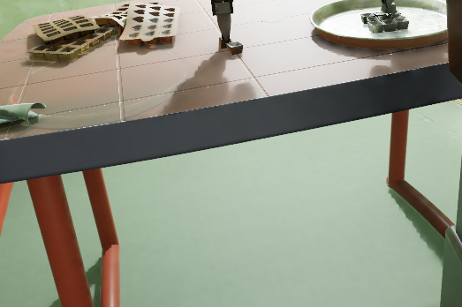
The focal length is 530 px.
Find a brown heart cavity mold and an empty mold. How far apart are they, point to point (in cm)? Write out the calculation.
Brown heart cavity mold: pixel (166, 19), depth ≈ 114.4 cm
Empty mold: pixel (80, 23), depth ≈ 112.3 cm
Gap across the image ≈ 18.0 cm
Depth gap = 114.4 - 112.3 = 2.1 cm
Total distance = sqrt(gap across the image^2 + depth gap^2) = sqrt(18.0^2 + 2.1^2) = 18.1 cm
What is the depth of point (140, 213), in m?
1.819
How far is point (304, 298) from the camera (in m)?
1.410
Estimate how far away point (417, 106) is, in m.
0.827
